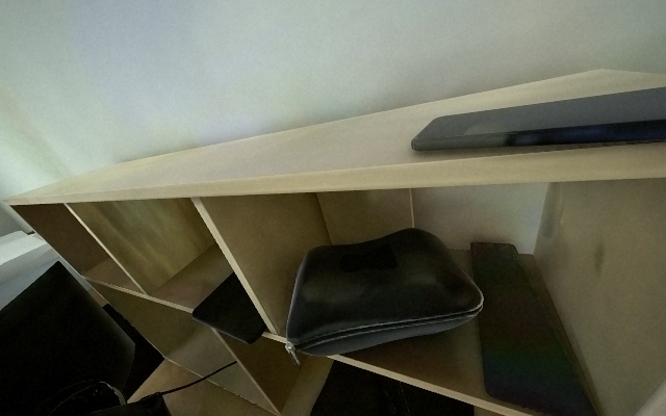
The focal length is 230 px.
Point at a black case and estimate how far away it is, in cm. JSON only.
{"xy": [366, 304], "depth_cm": 26.9}
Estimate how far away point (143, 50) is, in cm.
51.7
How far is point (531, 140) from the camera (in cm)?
12.0
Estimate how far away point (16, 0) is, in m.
0.579
